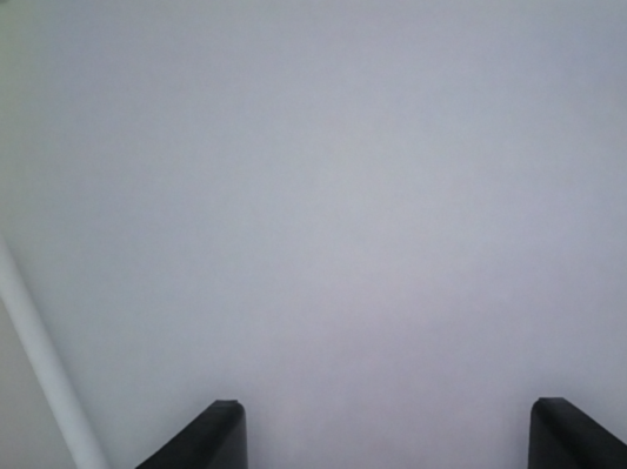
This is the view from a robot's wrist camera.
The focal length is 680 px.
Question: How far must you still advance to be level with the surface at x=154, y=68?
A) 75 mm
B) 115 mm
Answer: A

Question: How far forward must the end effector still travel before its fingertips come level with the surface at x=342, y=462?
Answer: 11 mm

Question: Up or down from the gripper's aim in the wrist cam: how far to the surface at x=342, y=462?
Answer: Down by 10 mm

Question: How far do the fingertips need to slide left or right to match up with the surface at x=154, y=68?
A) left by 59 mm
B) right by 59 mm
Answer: A

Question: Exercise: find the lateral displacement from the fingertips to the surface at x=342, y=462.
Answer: Left by 9 mm

